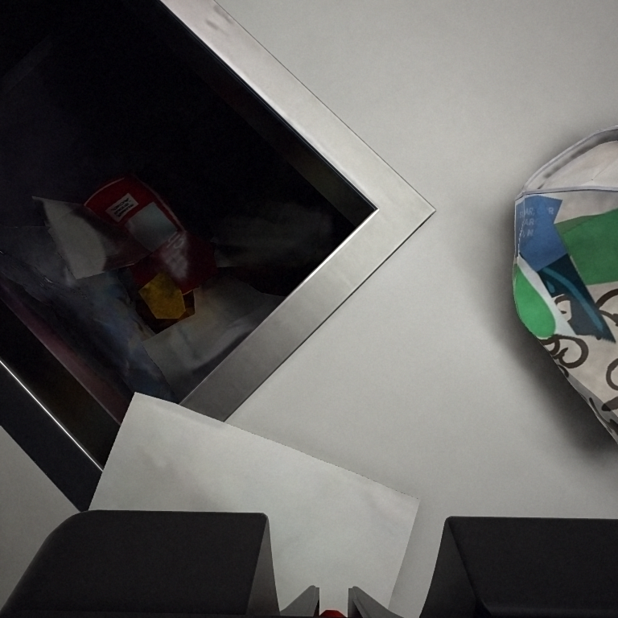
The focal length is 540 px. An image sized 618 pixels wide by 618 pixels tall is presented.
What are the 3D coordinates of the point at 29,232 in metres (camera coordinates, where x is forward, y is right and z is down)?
(0.445, -0.232, -0.063)

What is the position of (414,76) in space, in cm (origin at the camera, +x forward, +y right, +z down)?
(22.8, 4.5, -9.9)

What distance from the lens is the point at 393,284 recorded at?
219mm

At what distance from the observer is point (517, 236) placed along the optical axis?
0.661 feet

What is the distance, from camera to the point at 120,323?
497 millimetres

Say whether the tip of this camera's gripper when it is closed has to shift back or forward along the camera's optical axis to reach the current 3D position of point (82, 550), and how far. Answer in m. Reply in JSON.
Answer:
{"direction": "back", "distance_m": 0.102}

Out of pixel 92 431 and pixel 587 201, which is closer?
pixel 587 201

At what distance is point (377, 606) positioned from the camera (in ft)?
0.381

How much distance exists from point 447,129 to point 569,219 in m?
0.072

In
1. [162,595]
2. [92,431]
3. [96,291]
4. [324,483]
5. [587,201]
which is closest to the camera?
[162,595]

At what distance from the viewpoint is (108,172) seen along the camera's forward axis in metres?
0.704

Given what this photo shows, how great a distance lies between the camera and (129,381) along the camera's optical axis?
0.432 m

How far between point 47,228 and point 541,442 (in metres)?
0.418

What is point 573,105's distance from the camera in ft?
0.738

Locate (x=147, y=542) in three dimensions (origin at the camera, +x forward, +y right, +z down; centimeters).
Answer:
(4.6, -1.4, 2.0)

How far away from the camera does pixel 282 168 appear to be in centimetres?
58.3

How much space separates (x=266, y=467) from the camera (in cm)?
21.0

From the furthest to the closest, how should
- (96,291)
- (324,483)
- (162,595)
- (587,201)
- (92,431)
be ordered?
(96,291), (92,431), (324,483), (587,201), (162,595)

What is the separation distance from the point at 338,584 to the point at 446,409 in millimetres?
79

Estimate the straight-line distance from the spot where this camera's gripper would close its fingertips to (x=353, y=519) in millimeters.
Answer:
61

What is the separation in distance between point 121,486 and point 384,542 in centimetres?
10.5

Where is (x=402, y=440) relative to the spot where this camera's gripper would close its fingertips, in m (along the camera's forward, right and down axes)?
(0.065, 0.031, -0.028)

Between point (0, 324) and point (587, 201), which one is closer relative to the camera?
point (587, 201)

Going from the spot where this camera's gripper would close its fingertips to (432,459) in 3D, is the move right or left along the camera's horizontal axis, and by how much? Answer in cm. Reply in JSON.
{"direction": "right", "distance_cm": 4.2}

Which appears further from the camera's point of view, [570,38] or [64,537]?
[570,38]

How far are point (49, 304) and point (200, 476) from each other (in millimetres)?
282

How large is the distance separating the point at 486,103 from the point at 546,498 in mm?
162
